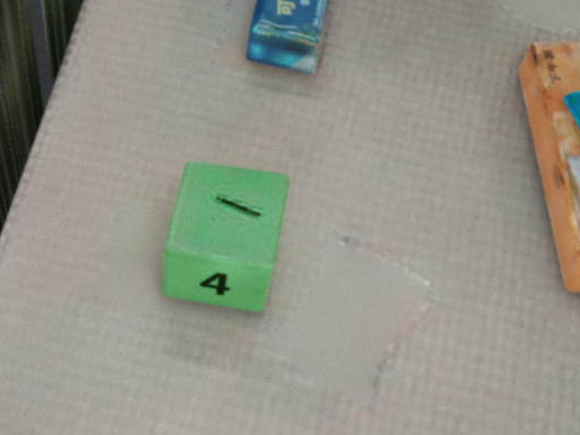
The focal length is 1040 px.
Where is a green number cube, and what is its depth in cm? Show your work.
Pixel: (208, 215)
Opposite edges: (210, 303), (235, 167)
Size in the image = √((235 - 210)² + (303 - 167)²) = 138 px
Real size ≈ 9.7 cm
Distance = focal length × real size / size in the image = 1040 × 9.7 / 138 = 73.1 cm
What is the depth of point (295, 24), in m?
0.808
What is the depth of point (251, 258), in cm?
67.1
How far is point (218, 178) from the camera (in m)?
0.701
